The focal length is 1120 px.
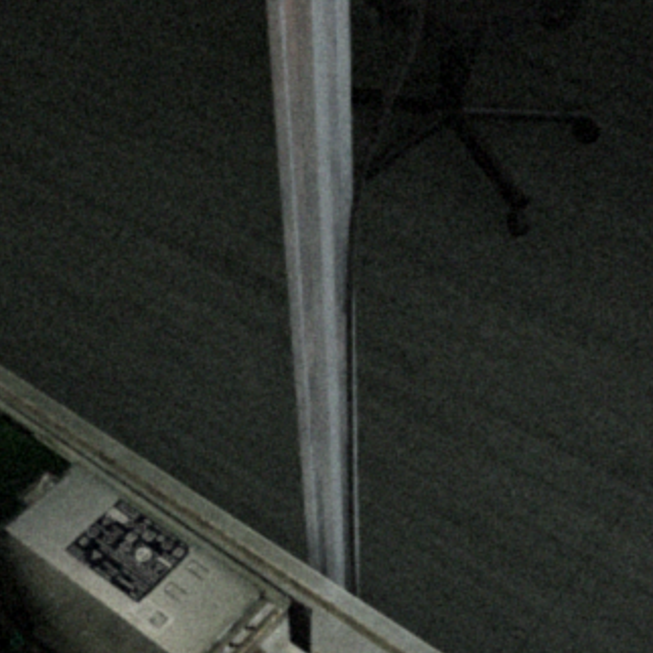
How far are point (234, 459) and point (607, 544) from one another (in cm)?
64.7

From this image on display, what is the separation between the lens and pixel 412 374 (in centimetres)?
208.8

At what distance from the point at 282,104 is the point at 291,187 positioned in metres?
0.053

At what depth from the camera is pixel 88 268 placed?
2335mm

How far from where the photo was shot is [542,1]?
2.094 meters

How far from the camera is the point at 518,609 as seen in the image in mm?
1720

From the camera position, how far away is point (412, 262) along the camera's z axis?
2313 mm

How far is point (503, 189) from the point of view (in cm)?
232.1

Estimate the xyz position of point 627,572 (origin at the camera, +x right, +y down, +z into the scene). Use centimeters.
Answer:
(47.7, 39.1, 176.3)

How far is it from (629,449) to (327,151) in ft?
4.819

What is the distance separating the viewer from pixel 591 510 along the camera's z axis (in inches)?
72.96

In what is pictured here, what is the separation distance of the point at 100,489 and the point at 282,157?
24.6 centimetres

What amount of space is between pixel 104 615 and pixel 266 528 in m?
1.199

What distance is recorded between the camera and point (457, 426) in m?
1.992

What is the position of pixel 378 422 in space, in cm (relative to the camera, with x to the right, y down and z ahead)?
(9.3, 17.4, 200.5)

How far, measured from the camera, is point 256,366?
2116mm

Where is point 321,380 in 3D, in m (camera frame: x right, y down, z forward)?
(-0.003, 0.035, 0.727)
